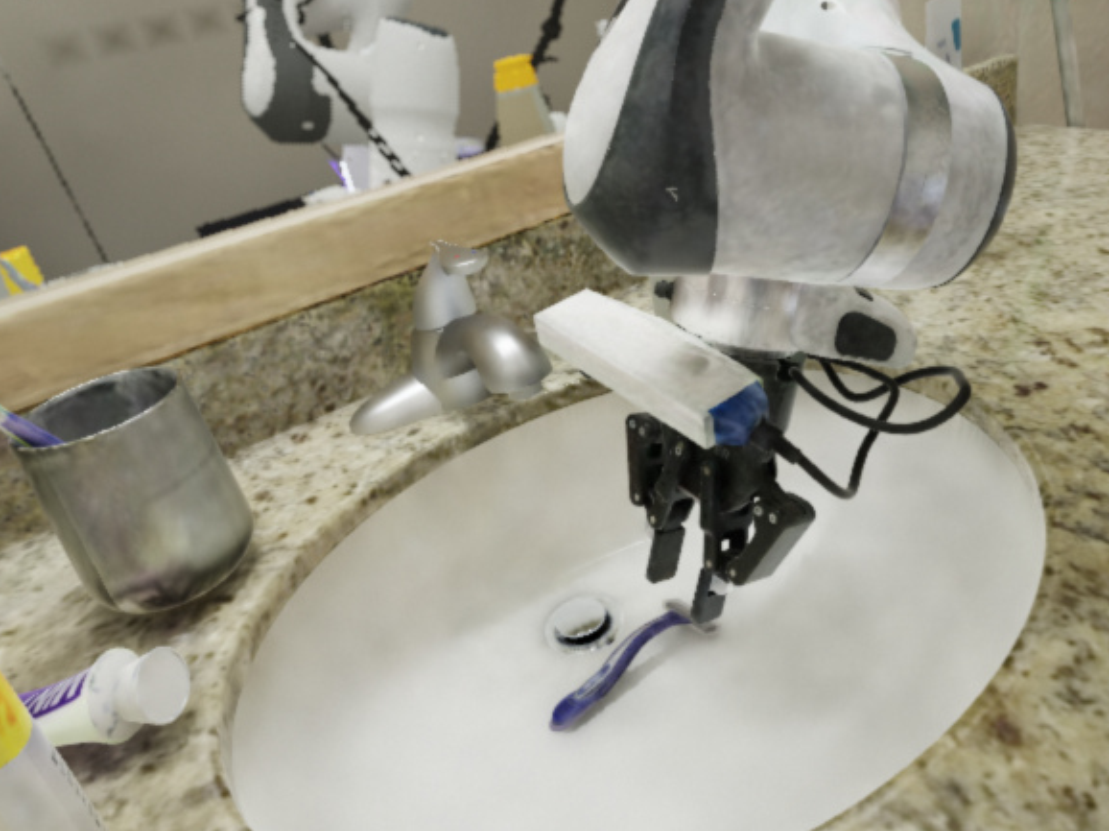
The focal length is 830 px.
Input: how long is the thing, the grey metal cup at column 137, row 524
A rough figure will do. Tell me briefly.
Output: Approximately 0.13 m.
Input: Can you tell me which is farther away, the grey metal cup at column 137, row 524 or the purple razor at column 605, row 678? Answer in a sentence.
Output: The purple razor sits farther back.
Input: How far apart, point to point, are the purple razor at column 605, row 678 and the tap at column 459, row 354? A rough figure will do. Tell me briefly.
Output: About 0.22 m, straight-line.
